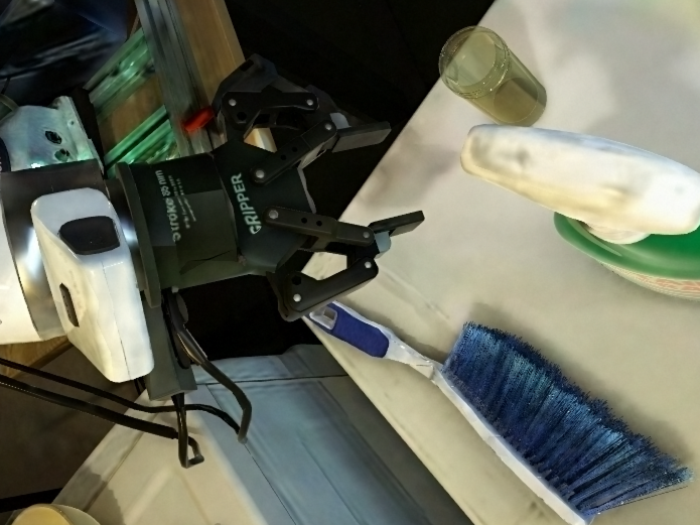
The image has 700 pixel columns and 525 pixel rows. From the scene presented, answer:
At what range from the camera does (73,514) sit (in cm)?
55.1

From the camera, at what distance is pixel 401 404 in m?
0.525

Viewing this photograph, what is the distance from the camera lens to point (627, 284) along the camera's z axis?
44.1 cm

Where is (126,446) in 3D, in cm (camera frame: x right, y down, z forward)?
(-20.0, 16.5, 58.3)

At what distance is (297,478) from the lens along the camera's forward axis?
55.7 cm

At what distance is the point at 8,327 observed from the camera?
30.9 centimetres

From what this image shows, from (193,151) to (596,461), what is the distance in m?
0.592

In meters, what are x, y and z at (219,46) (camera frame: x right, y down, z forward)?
(-0.172, -0.283, 0.844)

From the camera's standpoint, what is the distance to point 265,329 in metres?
1.868

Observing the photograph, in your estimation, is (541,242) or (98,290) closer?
(98,290)

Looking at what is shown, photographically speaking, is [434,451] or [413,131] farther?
[413,131]

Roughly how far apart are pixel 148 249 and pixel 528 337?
0.285 m

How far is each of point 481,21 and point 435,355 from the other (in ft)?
0.900

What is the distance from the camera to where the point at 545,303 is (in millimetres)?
471

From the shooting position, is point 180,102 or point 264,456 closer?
point 264,456

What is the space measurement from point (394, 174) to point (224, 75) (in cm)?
38.3

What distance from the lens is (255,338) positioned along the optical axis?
1.886m

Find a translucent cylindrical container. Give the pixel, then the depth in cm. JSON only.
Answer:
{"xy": [496, 90], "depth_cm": 42.1}
